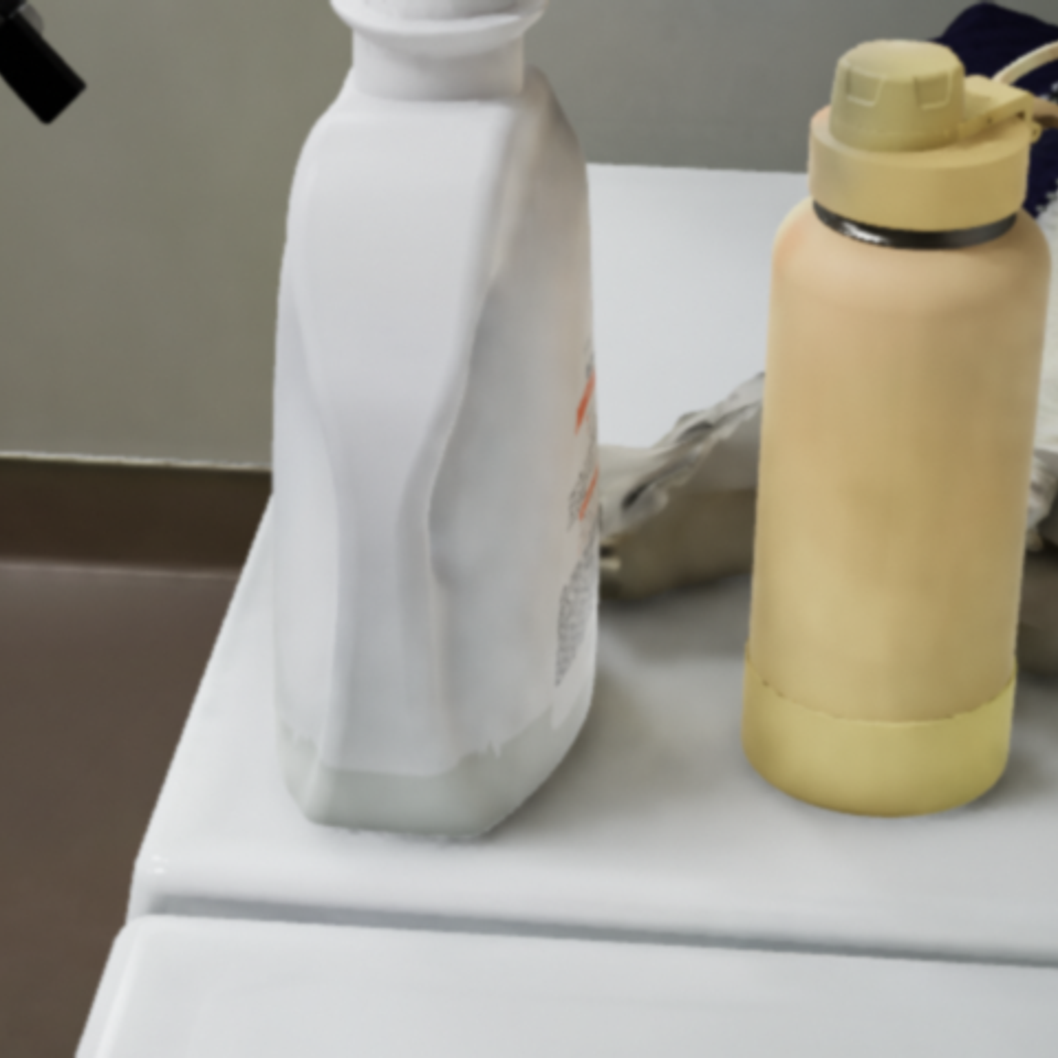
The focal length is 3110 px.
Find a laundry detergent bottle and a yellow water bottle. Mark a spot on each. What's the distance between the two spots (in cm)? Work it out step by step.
Laundry detergent bottle: pixel (459, 212), depth ≈ 97.0 cm
Yellow water bottle: pixel (909, 688), depth ≈ 104.2 cm
Offset in the image plane ≈ 21.5 cm
Depth offset = 104.2 - 97.0 = 7.2 cm
Total distance = √(offset in the image plane² + depth offset²) = √(21.5² + 7.2²) = 22.7 cm
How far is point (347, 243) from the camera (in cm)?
97.4
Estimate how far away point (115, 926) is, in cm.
297.1
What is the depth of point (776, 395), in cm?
102.7
